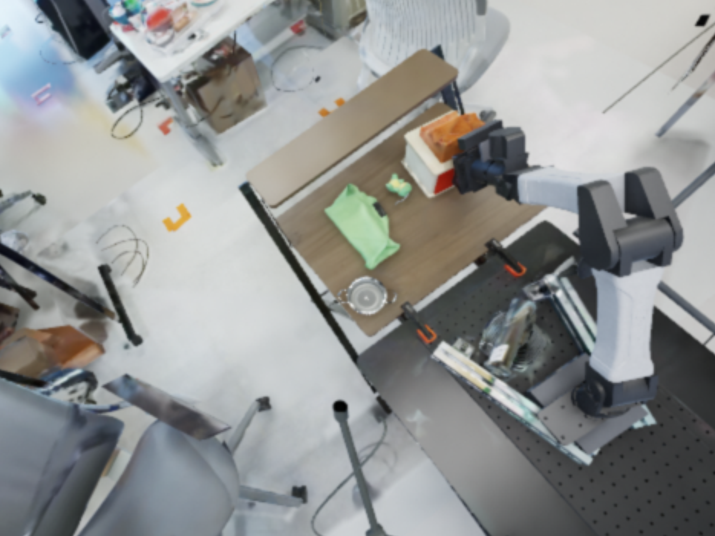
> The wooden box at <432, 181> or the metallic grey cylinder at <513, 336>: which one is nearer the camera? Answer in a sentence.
Measured from the camera, the closer of the wooden box at <432, 181> and the metallic grey cylinder at <513, 336> is the metallic grey cylinder.
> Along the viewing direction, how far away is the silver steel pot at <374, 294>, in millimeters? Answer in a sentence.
From where the picture was taken, the silver steel pot at <374, 294> is about 1003 mm away.
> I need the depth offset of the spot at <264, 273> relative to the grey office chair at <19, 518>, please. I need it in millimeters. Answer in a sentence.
The spot at <264, 273> is more remote from the camera than the grey office chair at <19, 518> by 1080 mm.
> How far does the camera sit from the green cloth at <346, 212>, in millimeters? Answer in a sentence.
The estimated depth of the green cloth at <346, 212> from the camera is 1085 mm.
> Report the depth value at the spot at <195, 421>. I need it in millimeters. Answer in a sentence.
The range from the camera to the spot at <195, 421> is 761 mm.
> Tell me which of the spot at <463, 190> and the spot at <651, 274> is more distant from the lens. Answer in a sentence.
Of the two, the spot at <463, 190> and the spot at <651, 274>, the farther is the spot at <463, 190>.
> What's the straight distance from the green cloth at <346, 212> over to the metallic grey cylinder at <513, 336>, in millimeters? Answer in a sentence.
The Euclidean distance from the green cloth at <346, 212> to the metallic grey cylinder at <513, 336> measures 511 mm.
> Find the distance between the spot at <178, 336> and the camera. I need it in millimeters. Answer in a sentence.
The distance from the camera to the spot at <178, 336> is 1671 mm.
